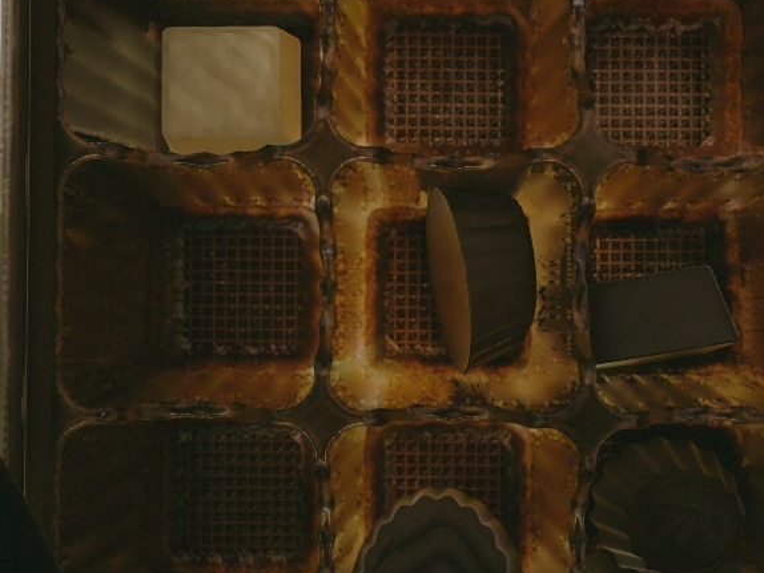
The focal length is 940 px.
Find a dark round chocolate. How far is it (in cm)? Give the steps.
Location: (660, 532)
Edge pixels: (595, 504), (743, 512)
Apparent size = sqrt((743 - 595)^2 + (512 - 504)^2) = 148 px
Actual size ≈ 2.9 cm
Depth = focal length * actual size / apparent size = 940 * 2.9 / 148 = 18.4 cm
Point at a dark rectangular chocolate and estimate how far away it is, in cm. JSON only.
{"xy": [663, 326], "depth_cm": 17.0}
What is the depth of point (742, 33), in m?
0.192
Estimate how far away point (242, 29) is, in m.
0.184
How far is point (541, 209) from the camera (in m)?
0.180
